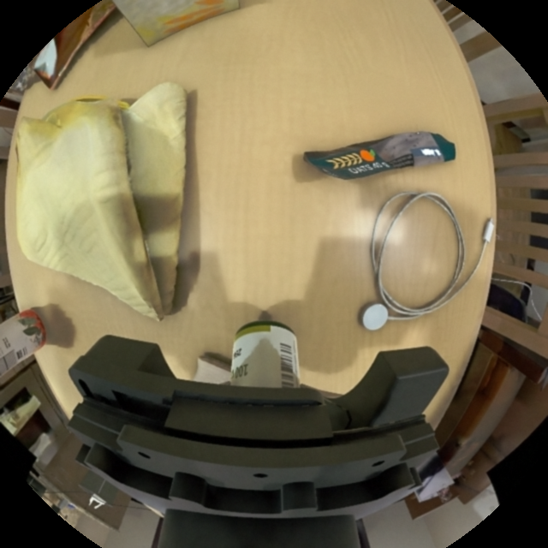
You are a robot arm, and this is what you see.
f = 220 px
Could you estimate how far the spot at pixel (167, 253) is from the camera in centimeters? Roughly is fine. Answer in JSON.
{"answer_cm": 17}

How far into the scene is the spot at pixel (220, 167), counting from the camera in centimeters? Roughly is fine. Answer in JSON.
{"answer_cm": 17}

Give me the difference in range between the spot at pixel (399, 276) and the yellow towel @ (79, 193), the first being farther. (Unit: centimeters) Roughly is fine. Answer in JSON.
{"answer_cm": 8}

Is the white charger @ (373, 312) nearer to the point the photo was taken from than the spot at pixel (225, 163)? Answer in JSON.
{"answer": false}

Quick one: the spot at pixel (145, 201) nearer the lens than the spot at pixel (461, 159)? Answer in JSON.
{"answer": true}

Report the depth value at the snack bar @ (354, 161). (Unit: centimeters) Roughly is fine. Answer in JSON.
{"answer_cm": 15}

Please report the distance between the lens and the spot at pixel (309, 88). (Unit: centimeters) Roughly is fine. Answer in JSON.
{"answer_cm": 15}

